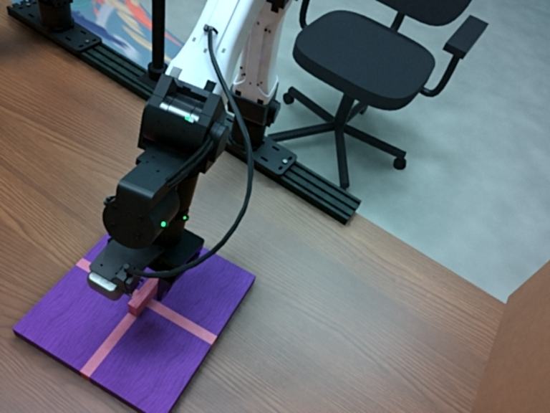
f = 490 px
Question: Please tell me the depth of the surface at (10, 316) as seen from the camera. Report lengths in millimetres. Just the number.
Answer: 657

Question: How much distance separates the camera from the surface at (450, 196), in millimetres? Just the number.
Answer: 2093

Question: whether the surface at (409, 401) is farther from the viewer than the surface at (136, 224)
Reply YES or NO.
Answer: YES.

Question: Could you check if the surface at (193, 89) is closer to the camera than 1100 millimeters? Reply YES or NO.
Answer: YES.

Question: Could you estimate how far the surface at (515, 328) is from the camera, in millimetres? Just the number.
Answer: 728

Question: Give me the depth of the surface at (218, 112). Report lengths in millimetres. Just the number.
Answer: 511

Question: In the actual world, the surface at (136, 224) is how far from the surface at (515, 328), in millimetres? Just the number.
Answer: 579

